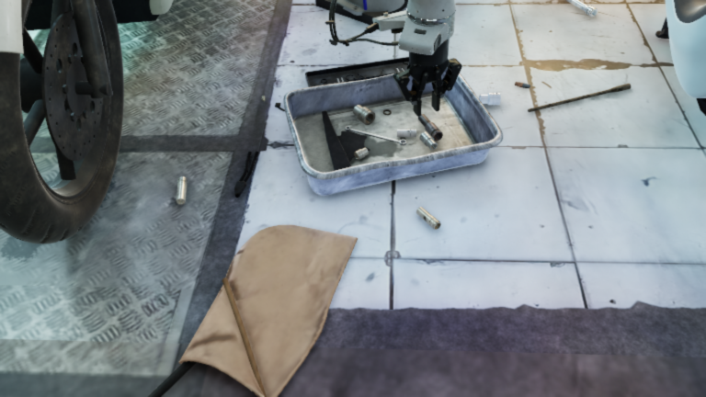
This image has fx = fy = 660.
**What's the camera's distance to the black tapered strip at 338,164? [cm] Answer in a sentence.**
The camera depth at the black tapered strip at 338,164 is 126.2 cm.

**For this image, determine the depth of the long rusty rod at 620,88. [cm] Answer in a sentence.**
Relative to the camera, the long rusty rod at 620,88 sits at a depth of 142.6 cm.

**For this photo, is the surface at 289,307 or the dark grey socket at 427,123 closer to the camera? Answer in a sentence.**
Between the surface at 289,307 and the dark grey socket at 427,123, the one that comes first in depth is the surface at 289,307.

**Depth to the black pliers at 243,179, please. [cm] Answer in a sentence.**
The distance from the camera to the black pliers at 243,179 is 125.8 cm.

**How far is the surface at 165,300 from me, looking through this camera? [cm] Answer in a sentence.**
The camera depth at the surface at 165,300 is 105.8 cm.

